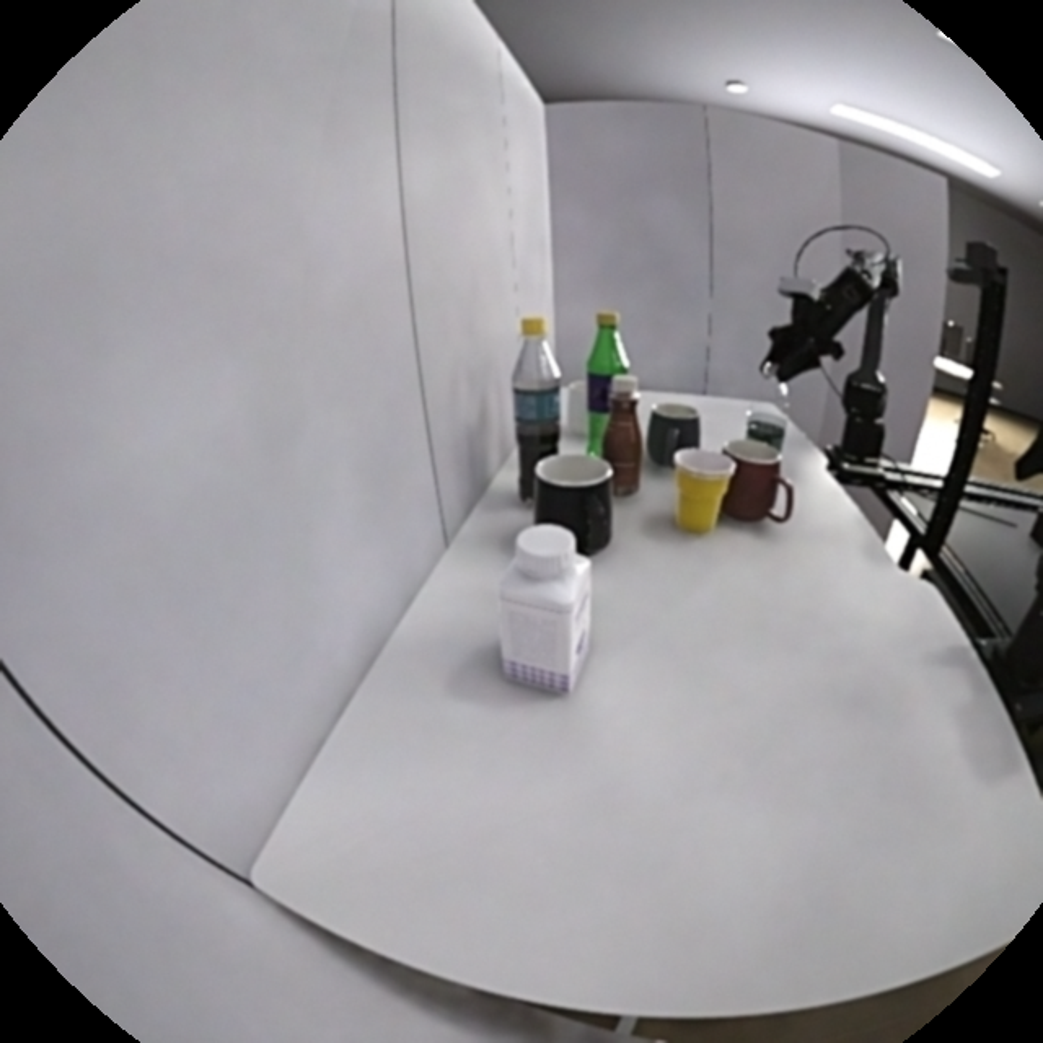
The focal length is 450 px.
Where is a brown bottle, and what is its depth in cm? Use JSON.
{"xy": [623, 413], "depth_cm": 54.5}
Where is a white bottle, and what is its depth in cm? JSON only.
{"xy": [556, 598], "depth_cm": 28.4}
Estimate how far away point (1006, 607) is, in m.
0.385
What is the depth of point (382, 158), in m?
0.281
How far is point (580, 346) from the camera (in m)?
1.113
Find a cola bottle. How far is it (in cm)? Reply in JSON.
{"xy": [533, 439], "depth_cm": 53.7}
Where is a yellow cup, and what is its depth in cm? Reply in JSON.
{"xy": [708, 489], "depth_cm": 47.6}
